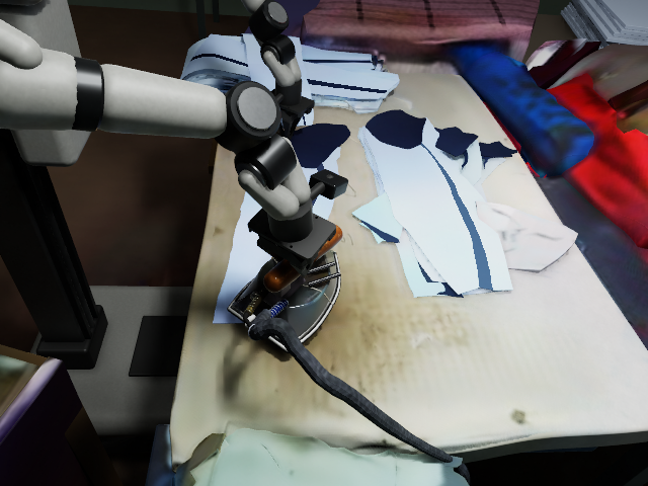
Input: Camera distance of pixel (355, 440)?
Options: 137.6 centimeters | 66.2 centimeters
Output: 66.2 centimeters
Input: How far does the camera sit from pixel (503, 53)?
Options: 70.4 centimeters | 146.0 centimeters | 302.7 centimeters | 627.7 centimeters
Output: 146.0 centimeters
Input: distance from camera to pixel (462, 246)?
Options: 21.0 centimeters | 199.1 centimeters | 94.1 centimeters | 44.5 centimeters
Output: 94.1 centimeters
Input: How far does pixel (394, 449) lie from the point of view of this shot?
Options: 216.2 centimeters | 65.8 centimeters | 391.8 centimeters | 119.3 centimeters
Output: 65.8 centimeters
Input: distance camera pixel (169, 396)
Options: 477.9 centimeters | 249.1 centimeters | 916.7 centimeters | 129.9 centimeters
Output: 129.9 centimeters
Input: pixel (221, 229) further from lens than pixel (586, 428)
Options: No | Yes
Output: Yes
Input: Any idea how far pixel (462, 246) is from pixel (355, 440)?
Options: 43.6 centimeters | 180.3 centimeters | 21.5 centimeters | 88.7 centimeters
Output: 43.6 centimeters
